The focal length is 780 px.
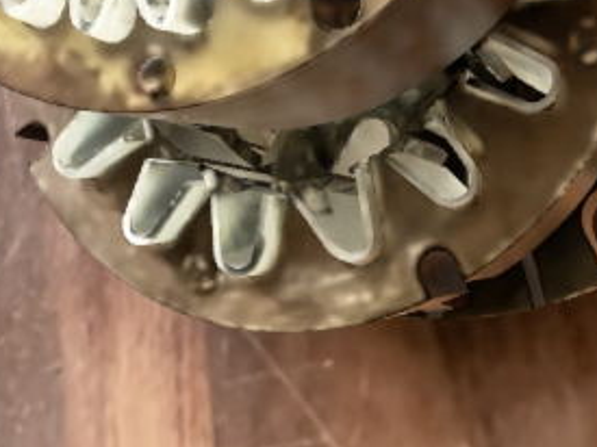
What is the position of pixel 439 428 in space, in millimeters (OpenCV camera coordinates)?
(28, 40, 150)

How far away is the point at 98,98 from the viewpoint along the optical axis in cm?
8.9

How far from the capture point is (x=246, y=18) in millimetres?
80

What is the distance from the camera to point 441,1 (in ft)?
0.26

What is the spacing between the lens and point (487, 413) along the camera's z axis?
0.15 m

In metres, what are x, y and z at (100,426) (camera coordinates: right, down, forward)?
(-0.037, 0.039, 0.165)

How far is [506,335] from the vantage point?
150 millimetres

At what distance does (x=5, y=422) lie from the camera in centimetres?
17.0

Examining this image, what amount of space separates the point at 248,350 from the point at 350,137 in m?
0.05

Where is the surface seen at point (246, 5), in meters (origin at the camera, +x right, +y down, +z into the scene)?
(-0.005, -0.022, 0.080)

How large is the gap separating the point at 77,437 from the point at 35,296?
0.098 feet

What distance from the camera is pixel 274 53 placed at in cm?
7.9

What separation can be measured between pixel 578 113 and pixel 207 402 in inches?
3.86

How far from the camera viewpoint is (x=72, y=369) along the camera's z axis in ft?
0.55

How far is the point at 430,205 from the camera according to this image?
0.10 meters
